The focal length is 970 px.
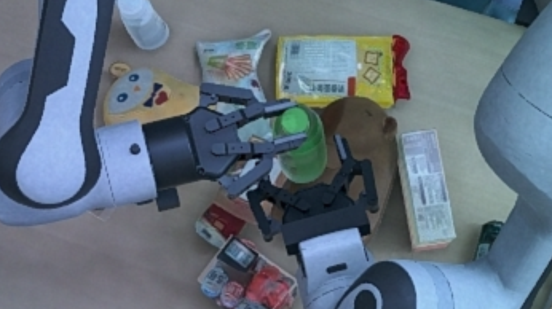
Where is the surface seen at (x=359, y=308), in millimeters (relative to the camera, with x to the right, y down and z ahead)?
(80, 148, 936)

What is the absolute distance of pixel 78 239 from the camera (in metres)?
1.416

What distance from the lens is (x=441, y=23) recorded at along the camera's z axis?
1.462 metres

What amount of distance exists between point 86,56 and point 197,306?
0.616m

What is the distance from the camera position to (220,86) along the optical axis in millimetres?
1070

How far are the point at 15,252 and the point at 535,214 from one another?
810 mm

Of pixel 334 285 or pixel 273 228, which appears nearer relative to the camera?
pixel 334 285

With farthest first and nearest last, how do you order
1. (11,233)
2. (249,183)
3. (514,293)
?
1. (11,233)
2. (249,183)
3. (514,293)

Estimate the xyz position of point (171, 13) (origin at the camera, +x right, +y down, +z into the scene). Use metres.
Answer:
(-0.160, -0.216, 1.490)

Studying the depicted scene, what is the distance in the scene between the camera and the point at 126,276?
1400 millimetres

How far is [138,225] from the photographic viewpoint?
4.648 ft

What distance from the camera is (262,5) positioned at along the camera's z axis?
1484 mm

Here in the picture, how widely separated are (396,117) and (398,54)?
90 mm

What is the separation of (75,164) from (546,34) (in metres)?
0.422

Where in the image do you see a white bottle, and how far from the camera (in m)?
(157,29), 1.428 m

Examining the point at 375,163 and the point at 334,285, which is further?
the point at 375,163

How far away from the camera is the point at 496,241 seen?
3.192 ft

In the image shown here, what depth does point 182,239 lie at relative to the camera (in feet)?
4.620

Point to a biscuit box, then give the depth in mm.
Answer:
(429,199), 1306 mm
